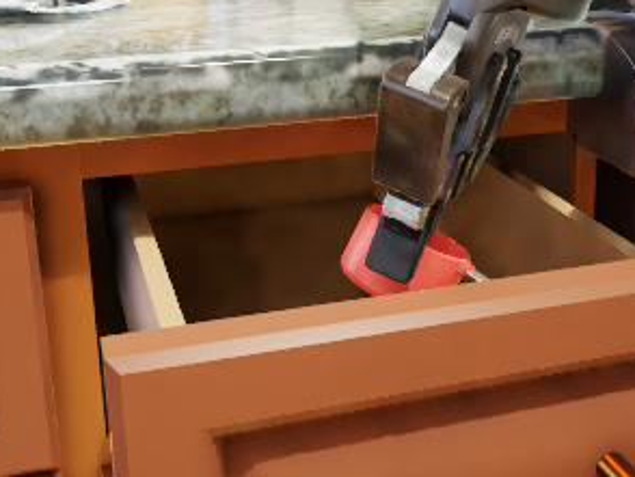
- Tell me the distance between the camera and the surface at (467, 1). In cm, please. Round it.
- 39 centimetres
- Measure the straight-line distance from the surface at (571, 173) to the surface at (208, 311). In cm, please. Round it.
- 24 centimetres
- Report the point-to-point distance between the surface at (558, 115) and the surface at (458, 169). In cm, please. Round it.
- 17 centimetres
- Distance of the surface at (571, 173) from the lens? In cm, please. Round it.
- 63 centimetres
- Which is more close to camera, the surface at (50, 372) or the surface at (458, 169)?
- The surface at (458, 169)
